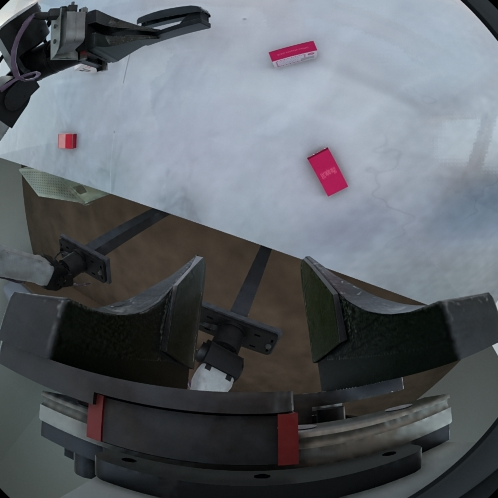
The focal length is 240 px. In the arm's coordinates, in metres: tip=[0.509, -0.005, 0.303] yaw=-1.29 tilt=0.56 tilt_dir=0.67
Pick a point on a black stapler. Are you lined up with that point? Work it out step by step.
Black stapler: at (199, 19)
Going straight down, the gripper lands at: (287, 184)
Offset right in the image ≈ -0.109 m
Offset up in the image ≈ 0.252 m
Image right, in the arm's axes = (cos(yaw), sin(yaw)) = (cos(-1.29), sin(-1.29)) = (0.277, -0.961)
Image up, in the arm's axes = (-sin(yaw), cos(yaw)) = (0.961, 0.277)
Move = offset right × image right + offset up × image up = -0.109 × (0.277, -0.961) + 0.252 × (0.961, 0.277) = (0.212, 0.175) m
Goal = tip + move = (0.509, -0.005) + (0.212, 0.175) = (0.721, 0.170) m
Distance to move = √(0.212² + 0.175²) = 0.275 m
Lined up (within 0.02 m)? 0.275 ≥ 0.02, so no
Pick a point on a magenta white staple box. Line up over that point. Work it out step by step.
Magenta white staple box: at (301, 54)
Going straight down, the gripper lands at: (287, 184)
Offset right in the image ≈ 0.021 m
Offset up in the image ≈ 0.201 m
Image right, in the arm's axes = (cos(yaw), sin(yaw)) = (cos(-1.29), sin(-1.29)) = (0.277, -0.961)
Image up, in the arm's axes = (-sin(yaw), cos(yaw)) = (0.961, 0.277)
Move = offset right × image right + offset up × image up = 0.021 × (0.277, -0.961) + 0.201 × (0.961, 0.277) = (0.199, 0.035) m
Goal = tip + move = (0.509, -0.005) + (0.199, 0.035) = (0.708, 0.030) m
Distance to move = √(0.199² + 0.035²) = 0.202 m
Lined up already (within 0.02 m)? 0.202 ≥ 0.02, so no
